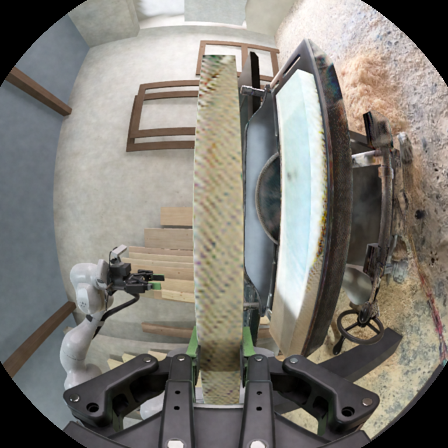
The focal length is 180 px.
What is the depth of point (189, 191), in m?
1.966
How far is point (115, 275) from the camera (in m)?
0.482
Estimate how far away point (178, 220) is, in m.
1.917
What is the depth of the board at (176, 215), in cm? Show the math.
Real span ~ 19.3 cm
Edge pixels: (176, 207), (176, 225)
Span in the image = 225 - 207 = 18 px
Depth = focal length * real span / span in the image = 180 * 19.3 / 18 = 193.0 cm
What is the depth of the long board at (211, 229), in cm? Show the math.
Real span ~ 2.8 cm
Edge pixels: (193, 229), (243, 229)
Span in the image = 243 - 193 = 50 px
Depth = focal length * real span / span in the image = 180 * 2.8 / 50 = 10.1 cm
